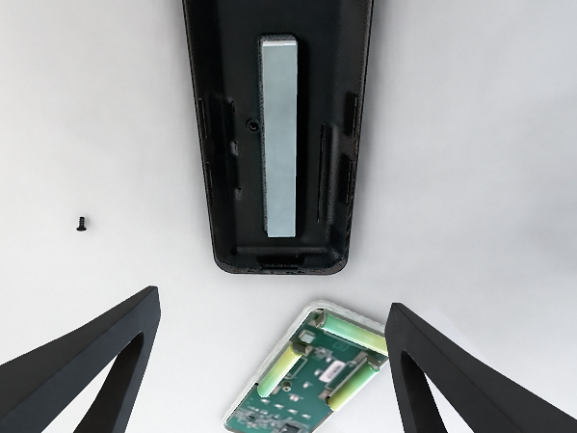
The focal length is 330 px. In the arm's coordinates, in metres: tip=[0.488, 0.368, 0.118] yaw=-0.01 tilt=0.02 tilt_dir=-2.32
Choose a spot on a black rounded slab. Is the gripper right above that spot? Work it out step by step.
Black rounded slab: pixel (291, 81)
Where the gripper would land: (276, 242)
Offset right in the picture: about 0.001 m
Offset up in the picture: about 0.070 m
Picture right, in the arm's axes = (cos(yaw), sin(yaw)) = (cos(-0.01), sin(-0.01)) = (1.000, -0.010)
Picture up, in the arm's axes = (-sin(yaw), cos(yaw)) = (0.010, 1.000)
Move = offset right * picture right + offset up * picture up = 0.001 * (1.000, -0.010) + 0.070 * (0.010, 1.000) = (0.002, 0.070) m
Goal = tip + move = (0.488, 0.368) + (0.002, 0.070) = (0.490, 0.438) m
Distance to move = sqrt(0.002^2 + 0.070^2) = 0.070 m
Lined up (within 0.02 m)? 0.070 >= 0.02, so no
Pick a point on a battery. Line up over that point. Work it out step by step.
Battery: pixel (368, 341)
Where the gripper would land: (276, 242)
Offset right in the picture: about 0.048 m
Offset up in the picture: about -0.050 m
Picture right, in the arm's axes = (cos(yaw), sin(yaw)) = (cos(-0.01), sin(-0.01)) = (1.000, -0.010)
Picture up, in the arm's axes = (-sin(yaw), cos(yaw)) = (0.010, 1.000)
Move = offset right * picture right + offset up * picture up = 0.048 * (1.000, -0.010) + (-0.050) * (0.010, 1.000) = (0.048, -0.050) m
Goal = tip + move = (0.488, 0.368) + (0.048, -0.050) = (0.536, 0.318) m
Distance to move = sqrt(0.048^2 + (-0.050)^2) = 0.069 m
Already lined up (within 0.02 m)? 0.069 >= 0.02, so no
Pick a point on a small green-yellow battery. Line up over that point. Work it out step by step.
Small green-yellow battery: pixel (354, 387)
Where the gripper would land: (276, 242)
Offset right in the picture: about 0.047 m
Offset up in the picture: about -0.086 m
Picture right, in the arm's axes = (cos(yaw), sin(yaw)) = (cos(-0.01), sin(-0.01)) = (1.000, -0.010)
Picture up, in the arm's axes = (-sin(yaw), cos(yaw)) = (0.010, 1.000)
Move = offset right * picture right + offset up * picture up = 0.047 * (1.000, -0.010) + (-0.086) * (0.010, 1.000) = (0.046, -0.086) m
Goal = tip + move = (0.488, 0.368) + (0.046, -0.086) = (0.534, 0.282) m
Distance to move = sqrt(0.046^2 + (-0.086)^2) = 0.098 m
Already lined up (within 0.02 m)? 0.098 >= 0.02, so no
